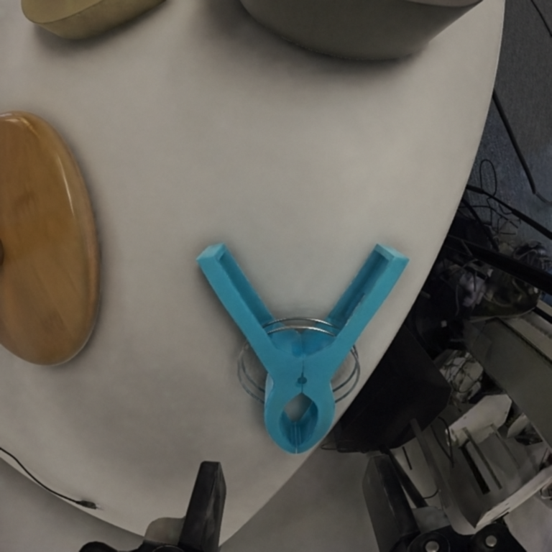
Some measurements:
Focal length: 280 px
Is the closest approach of the TCP's axis to pixel <310, 331> within 0.93 inches?
(A) No (B) Yes
A
Give the two-axis move, ignoring depth, that centers the gripper on the blue clamp at <282, 354>.
(A) left by 0.2 inches, up by 1.5 inches (B) left by 0.2 inches, down by 1.5 inches
A
Along the approach axis only, how far from the fingertips to pixel <310, 331>?
(A) 2.7 inches (B) 1.2 inches (C) 1.8 inches
C
Break down the path from the hand to pixel <221, 210> into its three gripper-frame parts.
(A) right by 1.2 inches, up by 3.7 inches, forward by 1.8 inches (B) right by 1.2 inches, down by 3.7 inches, forward by 1.8 inches (C) left by 1.2 inches, up by 3.7 inches, forward by 1.8 inches (D) left by 1.2 inches, down by 3.7 inches, forward by 1.8 inches
C
Find the gripper displacement, left-right and up-down in the camera view, that aligns it with pixel <205, 278>.
(A) left by 1.5 inches, down by 2.6 inches (B) right by 1.5 inches, down by 2.6 inches (C) right by 1.5 inches, up by 2.6 inches (D) left by 1.5 inches, up by 2.6 inches
D
